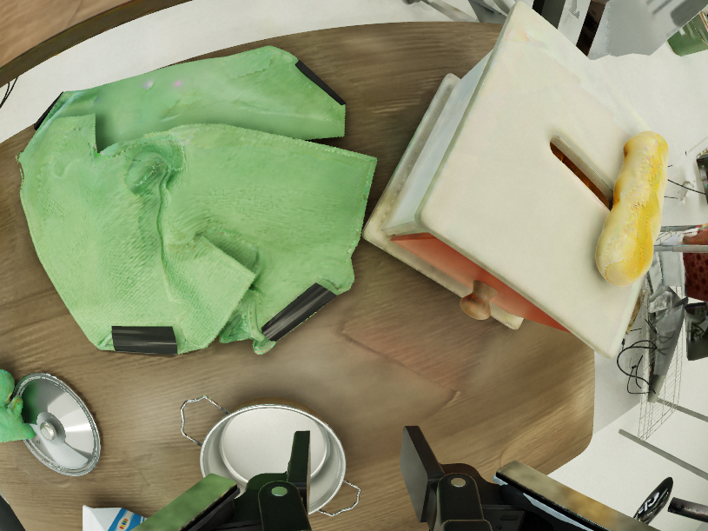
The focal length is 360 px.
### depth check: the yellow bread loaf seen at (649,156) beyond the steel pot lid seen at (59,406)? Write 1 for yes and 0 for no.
0

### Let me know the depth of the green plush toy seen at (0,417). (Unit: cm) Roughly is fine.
about 16cm

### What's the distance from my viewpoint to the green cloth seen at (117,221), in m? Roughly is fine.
about 0.19m

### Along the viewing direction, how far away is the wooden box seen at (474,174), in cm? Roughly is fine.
about 14cm

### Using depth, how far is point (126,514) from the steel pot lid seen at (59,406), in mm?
about 110mm

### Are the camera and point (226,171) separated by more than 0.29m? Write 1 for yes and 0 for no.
0

